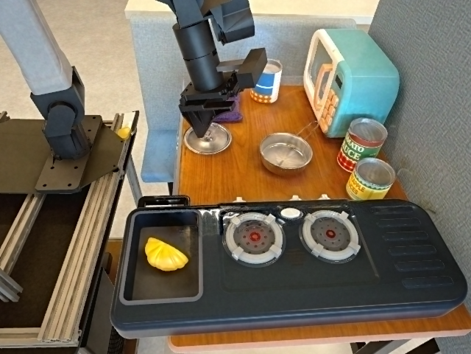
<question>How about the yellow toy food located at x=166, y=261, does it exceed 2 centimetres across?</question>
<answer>Yes.</answer>
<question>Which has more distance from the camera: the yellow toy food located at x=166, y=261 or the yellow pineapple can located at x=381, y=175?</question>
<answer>yellow pineapple can</answer>
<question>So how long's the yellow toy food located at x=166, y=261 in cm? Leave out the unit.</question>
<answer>5.8</answer>
